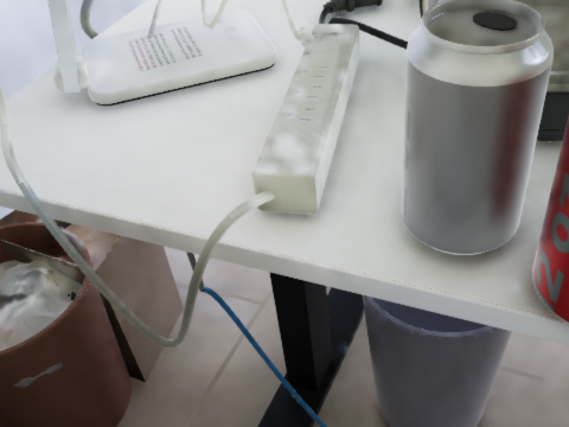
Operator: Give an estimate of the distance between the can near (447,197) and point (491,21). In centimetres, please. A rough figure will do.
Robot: around 8 cm
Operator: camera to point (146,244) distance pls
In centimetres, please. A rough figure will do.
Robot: around 114 cm
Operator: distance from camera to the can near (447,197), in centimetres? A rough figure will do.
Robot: around 30 cm
